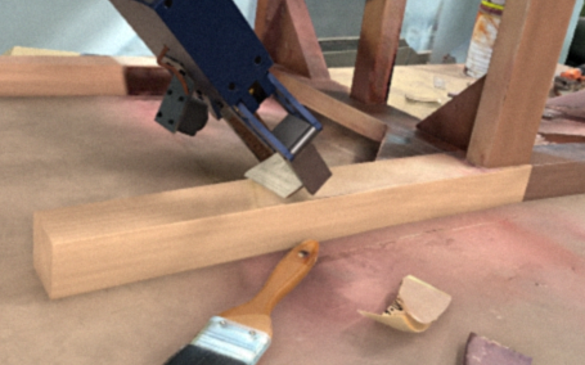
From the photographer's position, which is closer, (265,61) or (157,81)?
(265,61)

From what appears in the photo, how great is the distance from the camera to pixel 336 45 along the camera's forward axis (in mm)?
1905

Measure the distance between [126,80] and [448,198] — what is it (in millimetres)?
427

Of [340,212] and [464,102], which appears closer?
[340,212]

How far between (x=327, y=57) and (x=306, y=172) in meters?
1.42

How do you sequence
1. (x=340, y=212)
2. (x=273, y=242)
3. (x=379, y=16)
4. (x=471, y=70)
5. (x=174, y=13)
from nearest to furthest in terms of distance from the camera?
(x=174, y=13)
(x=273, y=242)
(x=340, y=212)
(x=379, y=16)
(x=471, y=70)

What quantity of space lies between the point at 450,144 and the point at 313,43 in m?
0.29

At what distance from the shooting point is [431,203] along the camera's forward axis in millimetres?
583

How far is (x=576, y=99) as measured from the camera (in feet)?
3.24

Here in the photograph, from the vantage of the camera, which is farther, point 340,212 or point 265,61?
point 340,212

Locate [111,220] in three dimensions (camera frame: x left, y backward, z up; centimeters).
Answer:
(11.3, -41.6, -2.4)

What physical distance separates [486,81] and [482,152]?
0.07 meters

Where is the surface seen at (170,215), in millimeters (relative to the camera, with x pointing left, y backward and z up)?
(80, -435, -21)

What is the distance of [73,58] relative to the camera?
0.80m

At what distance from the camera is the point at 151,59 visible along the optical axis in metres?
0.85

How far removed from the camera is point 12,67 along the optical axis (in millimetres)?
740

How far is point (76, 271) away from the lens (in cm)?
39.5

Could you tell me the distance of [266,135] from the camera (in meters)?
0.42

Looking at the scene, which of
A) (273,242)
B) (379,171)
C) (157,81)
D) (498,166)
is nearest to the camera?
(273,242)

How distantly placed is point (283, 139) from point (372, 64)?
14.55 inches

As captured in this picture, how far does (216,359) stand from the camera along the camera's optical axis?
1.137 feet

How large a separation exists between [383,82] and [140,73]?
29.6 centimetres

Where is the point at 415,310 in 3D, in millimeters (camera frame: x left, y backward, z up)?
(-77, -422, -80)
